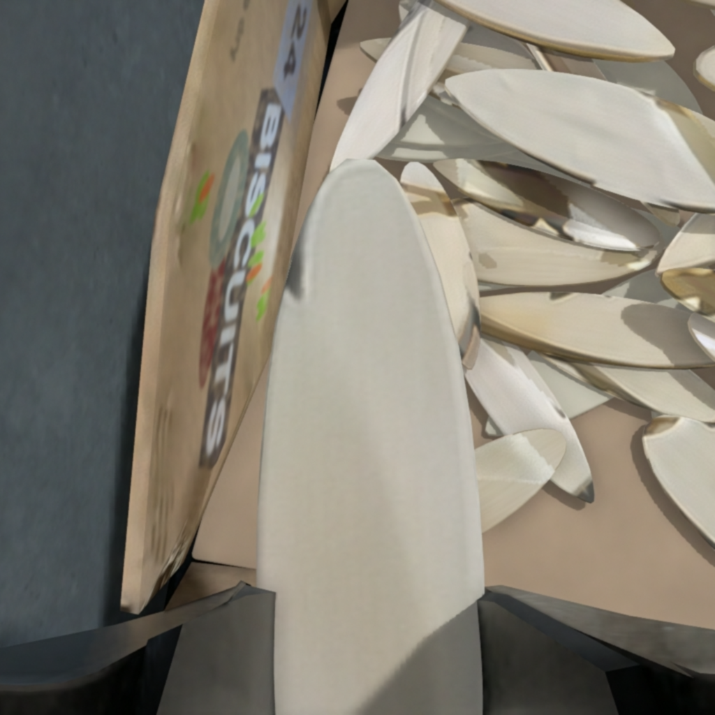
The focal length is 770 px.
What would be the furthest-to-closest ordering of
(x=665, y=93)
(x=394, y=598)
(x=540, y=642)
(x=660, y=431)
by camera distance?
(x=665, y=93) → (x=660, y=431) → (x=394, y=598) → (x=540, y=642)

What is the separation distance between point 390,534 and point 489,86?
20.5 cm

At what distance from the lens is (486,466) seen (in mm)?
258

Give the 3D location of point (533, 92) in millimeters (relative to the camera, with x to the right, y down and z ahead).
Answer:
(59, -89, 259)

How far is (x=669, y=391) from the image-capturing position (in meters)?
0.26

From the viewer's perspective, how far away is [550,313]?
0.27 metres

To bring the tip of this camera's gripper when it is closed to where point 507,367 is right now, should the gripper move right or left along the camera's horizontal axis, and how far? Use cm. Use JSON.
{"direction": "right", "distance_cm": 5.1}

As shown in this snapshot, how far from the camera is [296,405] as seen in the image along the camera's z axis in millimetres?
104

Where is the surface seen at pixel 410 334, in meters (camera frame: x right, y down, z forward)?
(0.007, -0.003, 0.101)

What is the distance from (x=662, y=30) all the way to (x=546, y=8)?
0.196 feet

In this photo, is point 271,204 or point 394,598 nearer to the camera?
point 394,598

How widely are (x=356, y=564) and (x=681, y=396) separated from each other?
190 millimetres

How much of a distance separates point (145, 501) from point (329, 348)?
0.257 feet

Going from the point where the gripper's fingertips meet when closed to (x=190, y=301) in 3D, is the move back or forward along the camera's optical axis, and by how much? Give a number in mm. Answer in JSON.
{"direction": "forward", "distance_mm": 92}

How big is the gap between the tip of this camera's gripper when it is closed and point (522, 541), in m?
0.17

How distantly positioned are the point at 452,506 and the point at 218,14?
15.1 centimetres

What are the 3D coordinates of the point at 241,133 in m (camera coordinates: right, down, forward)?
(-0.033, -0.064, 0.222)

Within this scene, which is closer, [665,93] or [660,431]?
[660,431]

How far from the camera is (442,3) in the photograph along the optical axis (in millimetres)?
274

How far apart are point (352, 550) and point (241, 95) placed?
15.8 centimetres

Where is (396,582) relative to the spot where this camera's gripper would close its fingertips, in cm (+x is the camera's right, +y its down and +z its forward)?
(0.4, -0.1, -0.4)

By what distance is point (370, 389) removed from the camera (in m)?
0.10

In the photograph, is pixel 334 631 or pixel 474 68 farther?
pixel 474 68

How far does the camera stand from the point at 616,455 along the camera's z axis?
0.858ft

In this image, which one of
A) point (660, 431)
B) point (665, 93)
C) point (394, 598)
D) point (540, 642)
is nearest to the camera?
point (540, 642)

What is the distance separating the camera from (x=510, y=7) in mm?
268

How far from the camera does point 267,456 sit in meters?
0.10
